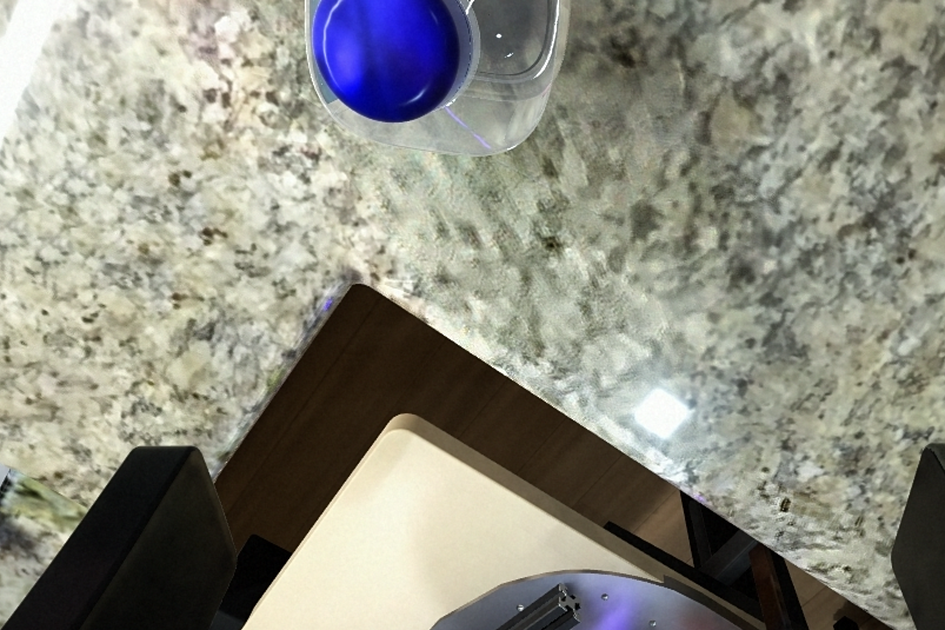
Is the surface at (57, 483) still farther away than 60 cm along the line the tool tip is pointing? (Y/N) N
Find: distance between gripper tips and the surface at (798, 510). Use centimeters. about 33.9 cm
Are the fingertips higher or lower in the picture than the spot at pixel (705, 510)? higher
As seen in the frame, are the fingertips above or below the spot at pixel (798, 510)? above
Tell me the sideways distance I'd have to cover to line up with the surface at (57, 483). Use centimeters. left by 28.3 cm
